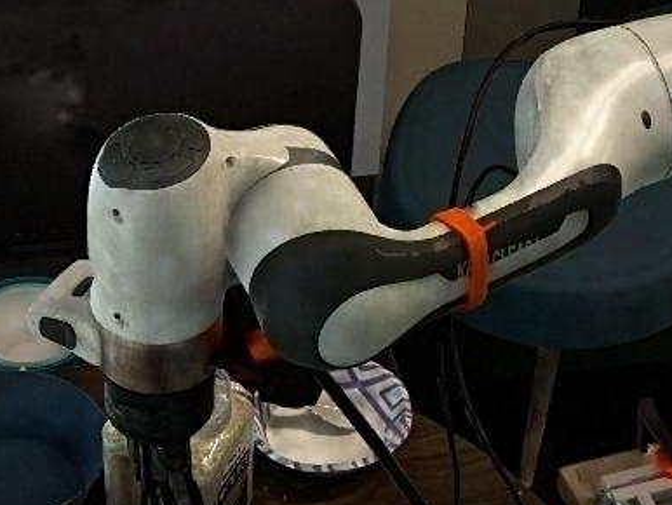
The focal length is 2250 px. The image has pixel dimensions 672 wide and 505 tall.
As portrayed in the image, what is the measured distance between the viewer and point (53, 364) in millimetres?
2907

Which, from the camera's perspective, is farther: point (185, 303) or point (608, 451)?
point (608, 451)

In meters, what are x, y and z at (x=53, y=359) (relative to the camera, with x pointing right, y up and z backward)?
(-0.369, -0.140, -2.920)

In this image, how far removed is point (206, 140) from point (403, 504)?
0.629 metres

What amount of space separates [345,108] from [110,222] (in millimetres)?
1778

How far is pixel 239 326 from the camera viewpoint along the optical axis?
5.007ft

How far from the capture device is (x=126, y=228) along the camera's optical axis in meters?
1.389

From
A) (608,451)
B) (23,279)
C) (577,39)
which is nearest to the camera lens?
(577,39)

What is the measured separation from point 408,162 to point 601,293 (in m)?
0.359

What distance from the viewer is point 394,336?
1.411 meters

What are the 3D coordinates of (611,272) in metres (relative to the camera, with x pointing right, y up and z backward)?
(0.380, -0.028, -3.110)

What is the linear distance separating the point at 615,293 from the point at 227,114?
0.589m

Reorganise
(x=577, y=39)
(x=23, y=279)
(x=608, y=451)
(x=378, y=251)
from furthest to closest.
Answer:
1. (x=608, y=451)
2. (x=23, y=279)
3. (x=577, y=39)
4. (x=378, y=251)

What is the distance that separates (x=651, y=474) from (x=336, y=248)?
3.176ft

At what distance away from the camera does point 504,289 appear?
10.177 feet

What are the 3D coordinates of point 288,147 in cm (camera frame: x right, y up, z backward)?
(-3.1, 6.8, -144.6)

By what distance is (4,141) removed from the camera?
306.4 cm

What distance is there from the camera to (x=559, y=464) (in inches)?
136.01

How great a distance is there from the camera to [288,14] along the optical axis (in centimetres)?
301.4

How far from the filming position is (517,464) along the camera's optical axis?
11.322 ft

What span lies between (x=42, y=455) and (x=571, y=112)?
0.694 m

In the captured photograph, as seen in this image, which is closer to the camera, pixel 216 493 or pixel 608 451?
pixel 216 493

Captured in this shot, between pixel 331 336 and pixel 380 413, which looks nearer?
pixel 331 336
